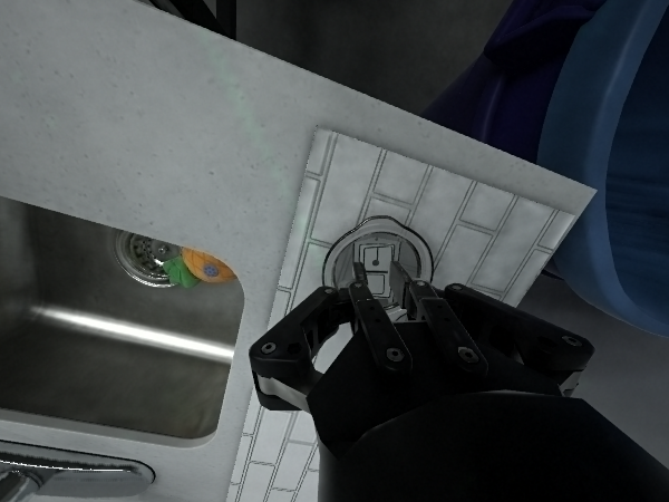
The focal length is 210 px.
camera distance: pixel (397, 354) less than pixel (534, 42)? Reply YES or NO.
YES
camera distance: pixel (21, 324) less than pixel (521, 79)? Reply YES or NO.
NO
What's the camera depth reading for pixel (634, 288), in centimetres?
32.6
